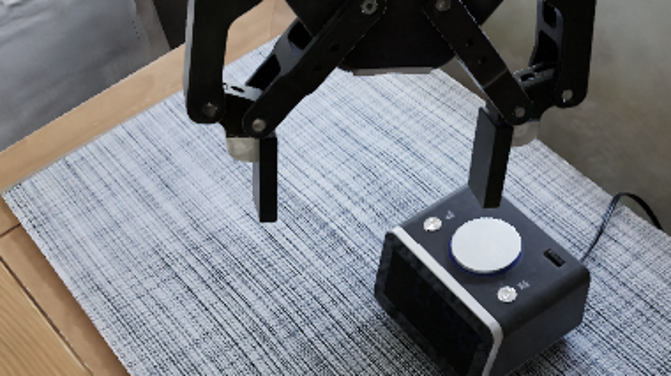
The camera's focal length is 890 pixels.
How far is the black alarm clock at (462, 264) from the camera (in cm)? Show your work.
Actual size ≈ 10.9 cm
Opposite edges: (415, 213), (542, 351)
Size in the image = √((542 − 415)² + (351 − 213)²) = 188 px
Distance = focal length × actual size ÷ size in the image = 890 × 10.9 ÷ 188 = 51.6 cm
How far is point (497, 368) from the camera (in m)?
0.501
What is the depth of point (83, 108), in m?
0.729
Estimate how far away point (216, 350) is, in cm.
56.9
